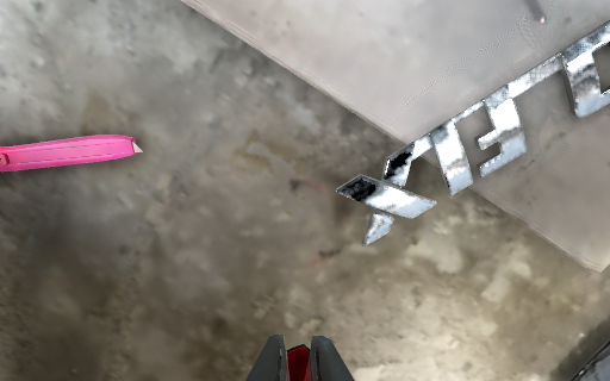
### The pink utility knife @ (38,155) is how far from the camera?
Roughly 24.0cm

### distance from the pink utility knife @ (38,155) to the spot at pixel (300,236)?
Roughly 16.3cm

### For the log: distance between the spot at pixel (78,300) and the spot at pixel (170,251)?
Roughly 7.5cm

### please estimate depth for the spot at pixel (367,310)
Roughly 28.0cm

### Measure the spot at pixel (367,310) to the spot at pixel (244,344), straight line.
Roughly 8.9cm

